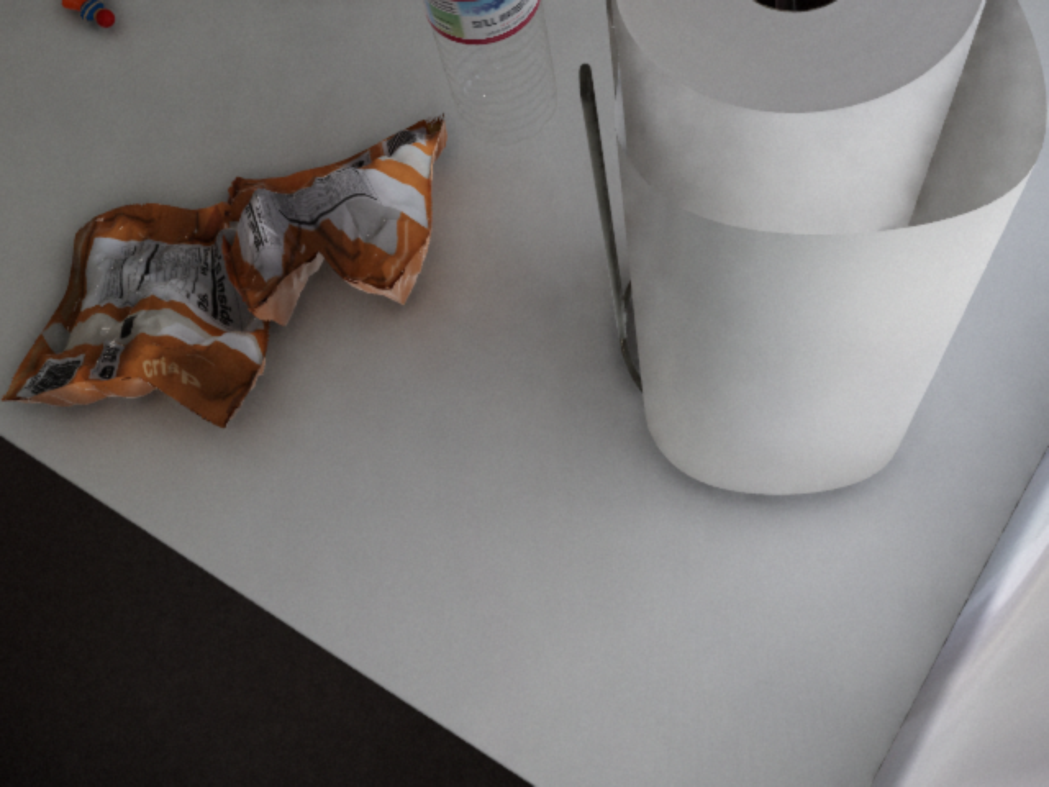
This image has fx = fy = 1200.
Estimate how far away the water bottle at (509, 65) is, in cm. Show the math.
Real span ≈ 6.1 cm
Endpoints: (445, 76), (552, 58)
Span in the image = √((552 - 445)² + (76 - 58)²) = 109 px
Depth = focal length · real span / span in the image = 1200 · 6.1 / 109 = 67.2 cm
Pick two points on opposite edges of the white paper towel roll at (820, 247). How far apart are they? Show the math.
Real span ≈ 12.2 cm
Endpoints: (628, 247), (994, 247)
Span in the image = 994 - 628 = 366 px
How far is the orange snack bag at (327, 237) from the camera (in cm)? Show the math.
Real span ≈ 11.9 cm
Endpoints: (226, 270), (432, 205)
Span in the image = √((432 - 226)² + (270 - 205)²) = 216 px
Depth = focal length · real span / span in the image = 1200 · 11.9 / 216 = 66.1 cm
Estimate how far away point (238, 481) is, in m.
0.664
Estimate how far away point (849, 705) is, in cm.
57.8
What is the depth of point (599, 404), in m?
0.653
